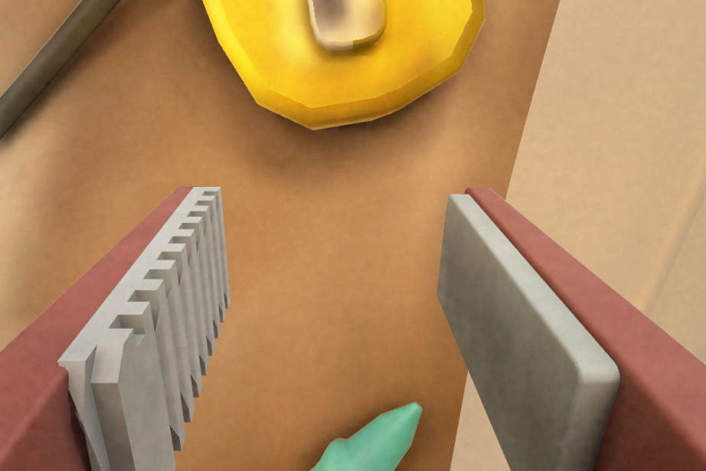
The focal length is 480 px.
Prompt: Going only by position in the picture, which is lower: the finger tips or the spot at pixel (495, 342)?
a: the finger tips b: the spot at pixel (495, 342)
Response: b

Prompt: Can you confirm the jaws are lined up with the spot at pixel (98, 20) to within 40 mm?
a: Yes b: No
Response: b

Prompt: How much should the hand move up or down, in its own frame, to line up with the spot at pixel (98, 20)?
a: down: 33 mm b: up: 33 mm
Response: b

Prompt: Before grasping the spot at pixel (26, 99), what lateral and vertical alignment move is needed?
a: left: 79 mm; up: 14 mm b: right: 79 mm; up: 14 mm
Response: a

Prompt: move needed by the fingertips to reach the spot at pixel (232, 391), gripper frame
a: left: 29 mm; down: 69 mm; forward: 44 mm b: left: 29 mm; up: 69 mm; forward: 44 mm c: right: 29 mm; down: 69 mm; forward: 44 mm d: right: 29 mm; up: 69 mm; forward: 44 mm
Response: a

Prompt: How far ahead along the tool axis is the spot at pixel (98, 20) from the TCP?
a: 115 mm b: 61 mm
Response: b

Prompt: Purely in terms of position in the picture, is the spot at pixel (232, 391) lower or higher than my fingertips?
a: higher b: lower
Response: b

